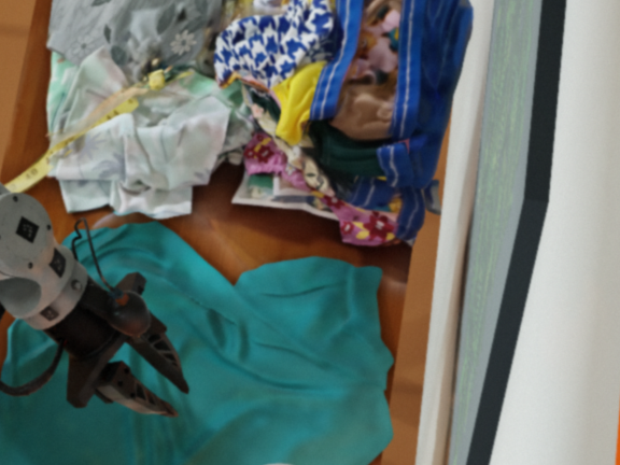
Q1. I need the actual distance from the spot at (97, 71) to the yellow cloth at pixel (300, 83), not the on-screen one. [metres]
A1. 0.24 meters.

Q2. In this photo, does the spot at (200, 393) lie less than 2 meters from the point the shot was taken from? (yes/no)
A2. No.

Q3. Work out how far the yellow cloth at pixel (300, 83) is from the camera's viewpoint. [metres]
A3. 4.27 meters.

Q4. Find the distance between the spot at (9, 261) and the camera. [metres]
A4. 3.89 meters.

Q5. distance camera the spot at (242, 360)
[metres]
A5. 4.24 meters.

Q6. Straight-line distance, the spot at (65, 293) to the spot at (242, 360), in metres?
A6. 0.35 meters.

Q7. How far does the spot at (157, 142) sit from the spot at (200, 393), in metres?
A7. 0.28 meters.

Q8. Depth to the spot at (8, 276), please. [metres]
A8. 3.91 meters.

